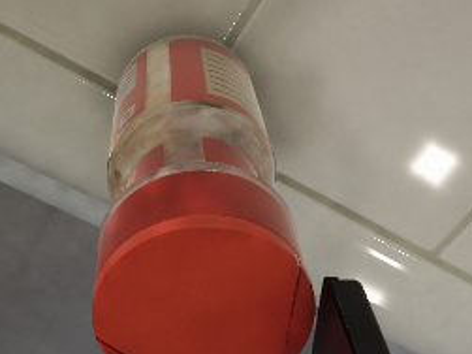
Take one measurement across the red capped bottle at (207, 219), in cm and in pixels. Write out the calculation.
Real size: about 4.0 cm
Endpoints: (97, 249), (283, 199)
Size in the image = sqrt((283 - 97)^2 + (249 - 199)^2) = 193 px
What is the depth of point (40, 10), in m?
0.219
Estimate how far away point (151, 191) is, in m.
0.144
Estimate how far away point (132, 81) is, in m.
0.206
